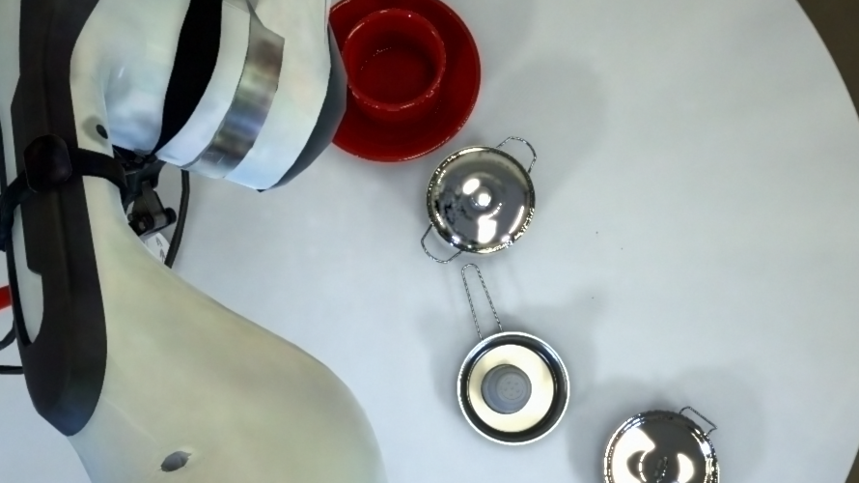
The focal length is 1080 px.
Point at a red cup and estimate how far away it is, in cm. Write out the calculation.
Position in the image: (384, 65)
Edges: (370, 13), (422, 117)
Size in the image = sqrt((422 - 370)^2 + (117 - 13)^2) = 116 px
Real size ≈ 10.8 cm
Distance from the camera = focal length * real size / size in the image = 1080 * 10.8 / 116 = 100.6 cm
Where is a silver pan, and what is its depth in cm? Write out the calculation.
Position in the image: (526, 430)
Edges: (468, 353), (559, 356)
Size in the image = sqrt((559 - 468)^2 + (356 - 353)^2) = 91 px
Real size ≈ 8.1 cm
Distance from the camera = focal length * real size / size in the image = 1080 * 8.1 / 91 = 96.1 cm
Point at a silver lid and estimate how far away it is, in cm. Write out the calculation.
Position in the image: (490, 196)
Edges: (426, 200), (535, 200)
Size in the image = 535 - 426 = 109 px
Real size ≈ 9.5 cm
Distance from the camera = focal length * real size / size in the image = 1080 * 9.5 / 109 = 94.1 cm
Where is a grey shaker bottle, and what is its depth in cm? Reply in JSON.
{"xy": [510, 381], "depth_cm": 91.6}
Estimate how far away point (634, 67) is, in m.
1.028
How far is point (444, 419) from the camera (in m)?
0.986
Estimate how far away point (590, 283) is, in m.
1.000
